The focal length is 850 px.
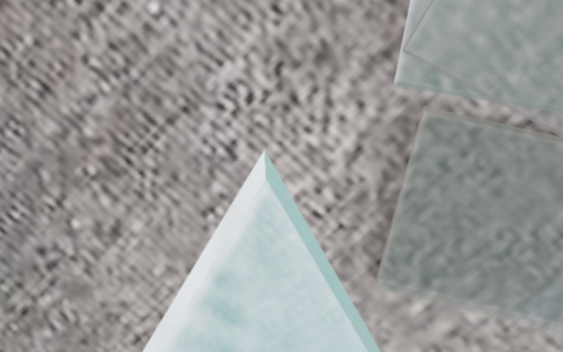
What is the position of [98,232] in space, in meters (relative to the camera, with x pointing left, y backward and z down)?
(0.052, -0.238, 0.016)

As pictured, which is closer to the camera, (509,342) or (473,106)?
(473,106)

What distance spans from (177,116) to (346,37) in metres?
0.05

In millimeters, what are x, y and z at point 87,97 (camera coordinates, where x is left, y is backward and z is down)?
(52, -225, -21)

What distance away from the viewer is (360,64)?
0.21m

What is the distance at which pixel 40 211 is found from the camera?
0.782ft

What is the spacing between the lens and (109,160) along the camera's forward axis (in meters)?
0.23

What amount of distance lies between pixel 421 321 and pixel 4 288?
12.1cm

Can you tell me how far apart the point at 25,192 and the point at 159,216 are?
0.129 feet

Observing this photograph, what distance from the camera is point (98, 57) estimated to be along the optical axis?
0.22 m

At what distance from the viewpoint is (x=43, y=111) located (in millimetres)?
228

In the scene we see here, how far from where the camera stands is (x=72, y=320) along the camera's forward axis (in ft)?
0.82

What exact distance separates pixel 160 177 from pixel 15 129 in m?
0.04

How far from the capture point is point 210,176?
0.748ft

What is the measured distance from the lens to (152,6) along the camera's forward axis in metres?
0.21

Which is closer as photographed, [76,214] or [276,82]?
[276,82]

